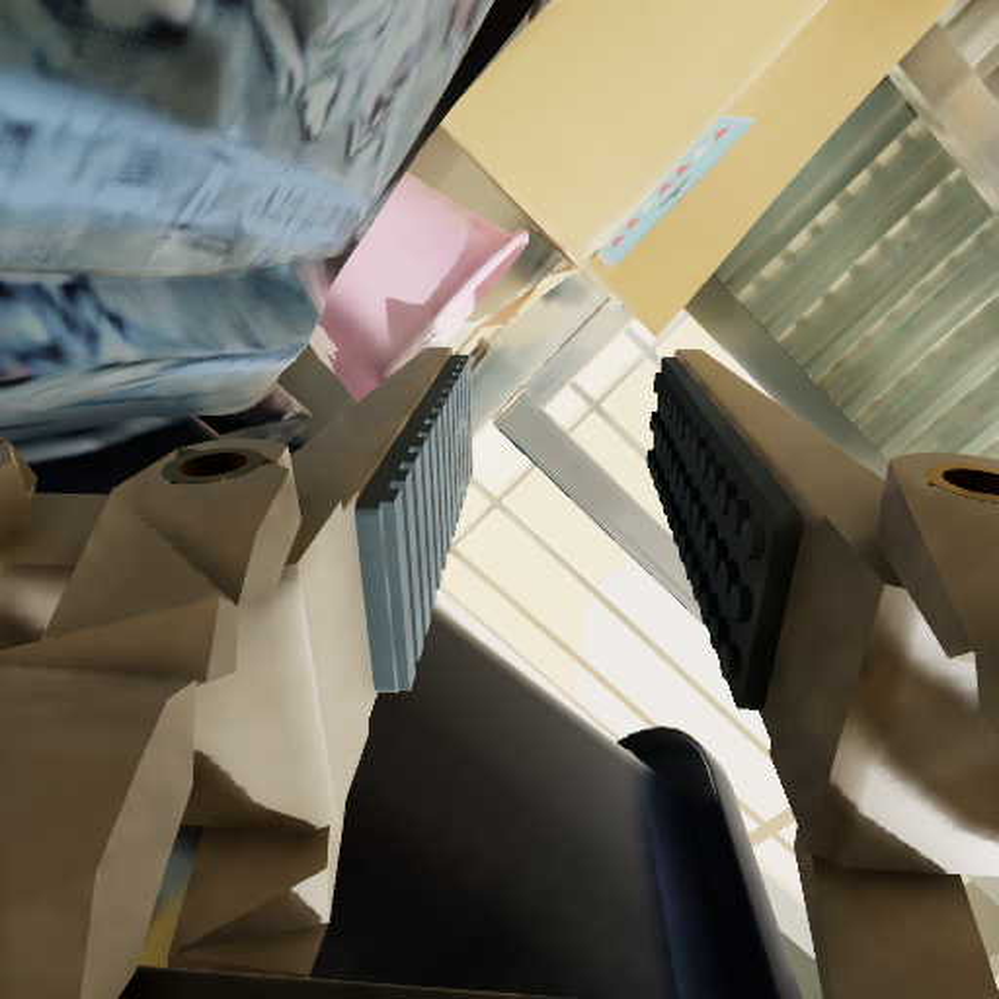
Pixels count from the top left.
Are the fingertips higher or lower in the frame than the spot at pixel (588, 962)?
Higher
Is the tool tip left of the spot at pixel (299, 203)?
No
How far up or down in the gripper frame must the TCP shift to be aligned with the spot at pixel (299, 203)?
0.030 m up
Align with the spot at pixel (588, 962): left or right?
Right
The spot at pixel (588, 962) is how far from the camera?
0.182 m
